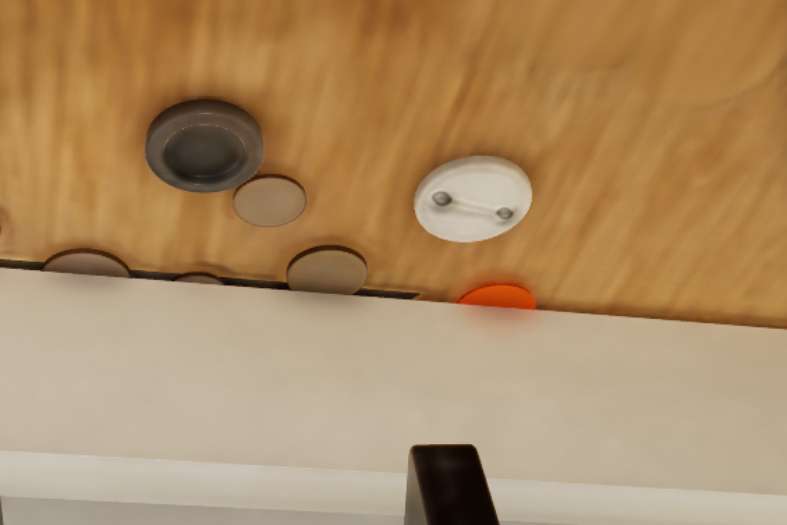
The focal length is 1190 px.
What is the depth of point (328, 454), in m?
0.281
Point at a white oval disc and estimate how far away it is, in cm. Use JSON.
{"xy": [495, 192], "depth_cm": 28.3}
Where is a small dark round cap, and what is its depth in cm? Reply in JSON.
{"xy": [199, 139], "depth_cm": 26.9}
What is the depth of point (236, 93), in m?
0.264
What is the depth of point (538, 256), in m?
0.309
